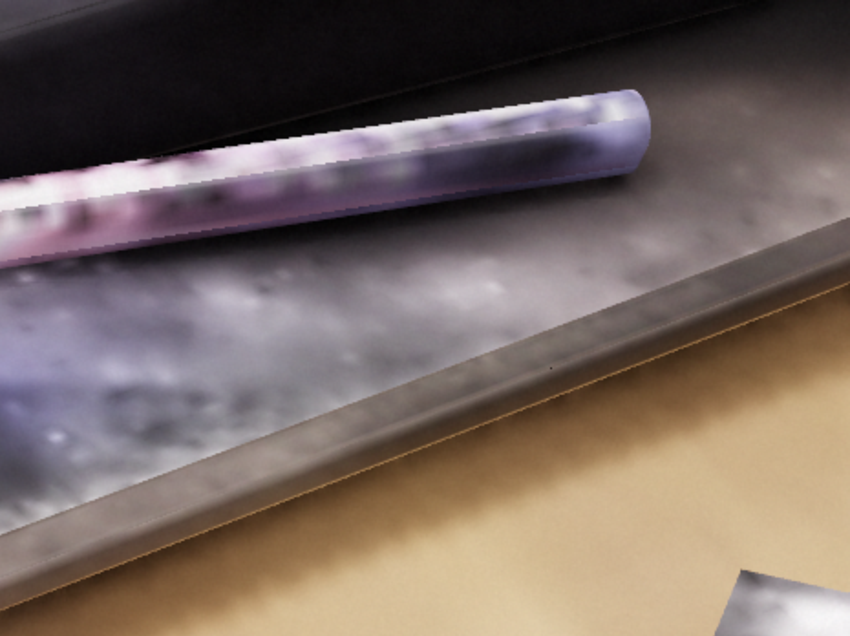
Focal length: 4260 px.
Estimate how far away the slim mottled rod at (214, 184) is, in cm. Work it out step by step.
Actual size ≈ 1.2 cm
Endpoints: (210, 149), (222, 235)
Size in pixels = √((222 − 210)² + (235 − 149)²) = 87 px
Depth = focal length × actual size ÷ size in pixels = 4260 × 1.2 ÷ 87 = 58.8 cm
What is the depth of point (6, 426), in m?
0.522
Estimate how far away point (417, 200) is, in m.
0.564
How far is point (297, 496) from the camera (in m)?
0.499
